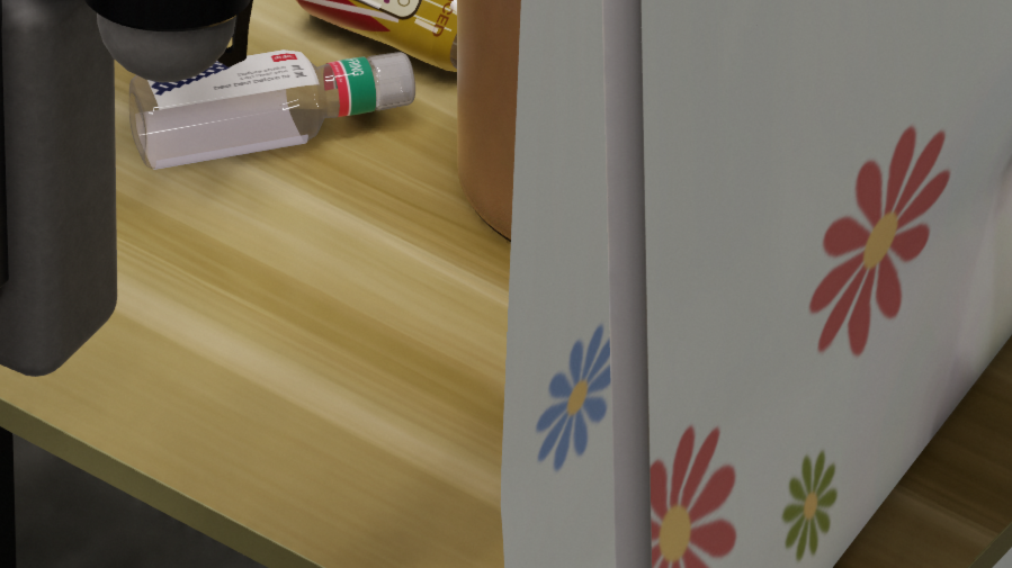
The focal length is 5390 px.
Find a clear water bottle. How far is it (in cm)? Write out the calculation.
Position in the image: (267, 86)
Edge pixels: (130, 124), (414, 75)
Size in the image = sqrt((414 - 130)^2 + (124 - 75)^2) = 288 px
Physical size ≈ 20.2 cm
Depth = focal length * physical size / size in the image = 5390 * 20.2 / 288 = 378.0 cm
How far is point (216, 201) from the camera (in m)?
3.727
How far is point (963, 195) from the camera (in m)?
3.473
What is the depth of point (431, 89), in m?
3.838
